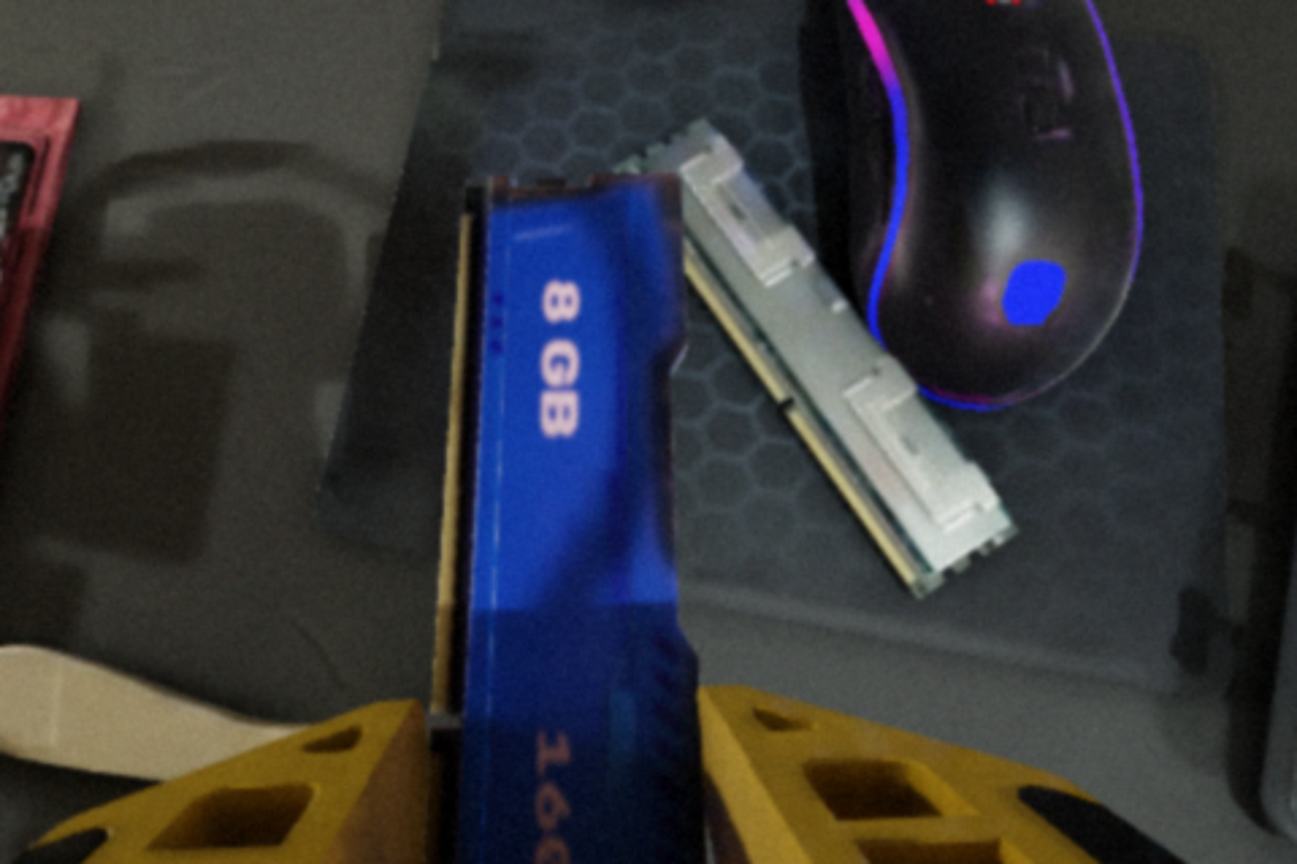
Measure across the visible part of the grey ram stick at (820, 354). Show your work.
Actual size ≈ 13.0 cm
Edges: (670, 144), (970, 563)
Size in pixels = √((970 - 670)² + (563 - 144)²) = 515 px
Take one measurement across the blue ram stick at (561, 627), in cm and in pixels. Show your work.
Actual size ≈ 3.1 cm
Edges: (435, 627), (678, 627)
Size in pixels = 678 - 435 = 243 px
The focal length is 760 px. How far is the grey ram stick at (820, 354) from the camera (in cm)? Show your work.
Depth = focal length × actual size / size in pixels = 760 × 13.0 / 515 = 19.2 cm
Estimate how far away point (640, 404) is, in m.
0.103
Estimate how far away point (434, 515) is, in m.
0.187
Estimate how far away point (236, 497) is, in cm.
19.2
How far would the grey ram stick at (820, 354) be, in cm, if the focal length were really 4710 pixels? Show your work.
Depth = focal length × actual size / size in pixels = 4710 × 13.0 / 515 = 118.9 cm
